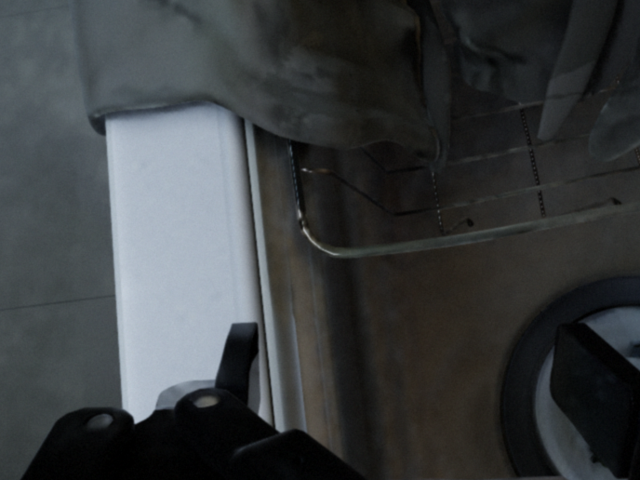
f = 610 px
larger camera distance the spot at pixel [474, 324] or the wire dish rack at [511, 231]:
The spot at pixel [474, 324].
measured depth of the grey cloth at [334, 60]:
10.9 in.
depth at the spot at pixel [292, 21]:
10.0 in.
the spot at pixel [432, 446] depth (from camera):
15.9 in.
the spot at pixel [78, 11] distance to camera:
10.1 in.
